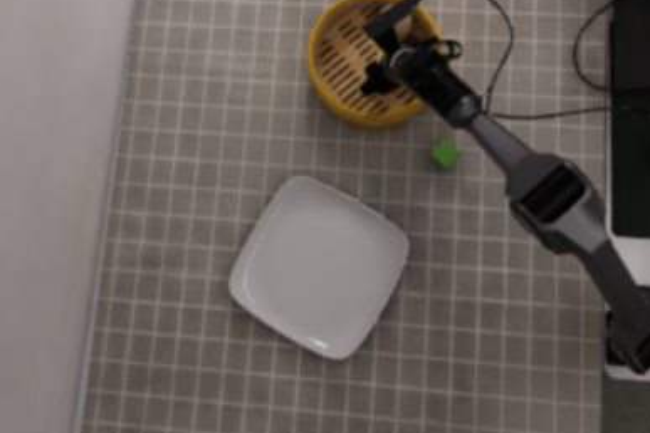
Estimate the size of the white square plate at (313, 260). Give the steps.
Real size ≈ 23.9 cm
Edge pixels: (280, 332), (359, 201)
Size in pixels = √((359 − 280)² + (332 − 201)²) = 153 px
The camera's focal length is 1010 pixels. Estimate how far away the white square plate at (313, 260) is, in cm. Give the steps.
Depth = focal length × real size ÷ size in pixels = 1010 × 23.9 ÷ 153 = 157.8 cm
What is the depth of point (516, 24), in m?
1.693
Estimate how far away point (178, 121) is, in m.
1.716
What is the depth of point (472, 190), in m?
1.625
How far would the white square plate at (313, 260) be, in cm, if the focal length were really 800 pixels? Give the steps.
Depth = focal length × real size ÷ size in pixels = 800 × 23.9 ÷ 153 = 125.0 cm
